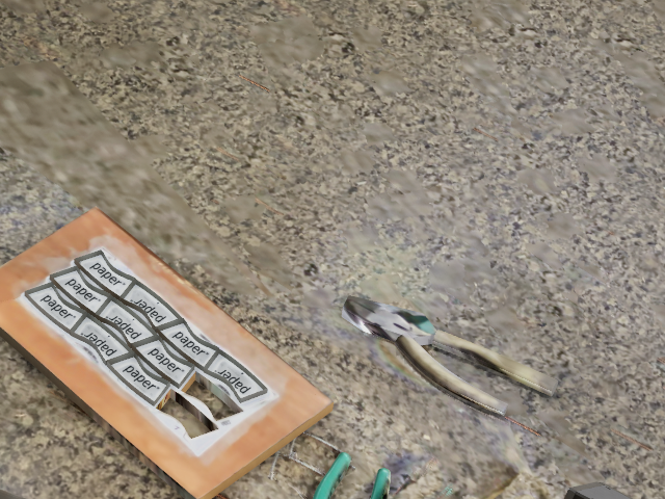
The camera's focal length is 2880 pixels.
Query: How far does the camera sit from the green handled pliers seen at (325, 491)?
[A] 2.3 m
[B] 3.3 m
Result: A
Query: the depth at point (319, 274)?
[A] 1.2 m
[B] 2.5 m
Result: B
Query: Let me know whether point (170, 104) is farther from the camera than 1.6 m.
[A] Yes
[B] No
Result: A
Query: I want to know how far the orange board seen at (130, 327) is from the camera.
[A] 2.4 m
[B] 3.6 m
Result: A
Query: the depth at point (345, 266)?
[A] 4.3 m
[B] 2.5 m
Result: B
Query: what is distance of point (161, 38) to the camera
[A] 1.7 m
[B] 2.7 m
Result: B
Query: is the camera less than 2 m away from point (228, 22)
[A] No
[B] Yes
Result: A
